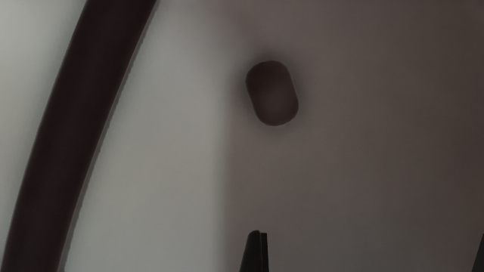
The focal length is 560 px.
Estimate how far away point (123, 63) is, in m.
0.137
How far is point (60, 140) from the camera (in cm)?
13.9
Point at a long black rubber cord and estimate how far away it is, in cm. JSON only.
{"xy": [29, 240], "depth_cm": 14.7}
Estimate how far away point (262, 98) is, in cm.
14.4
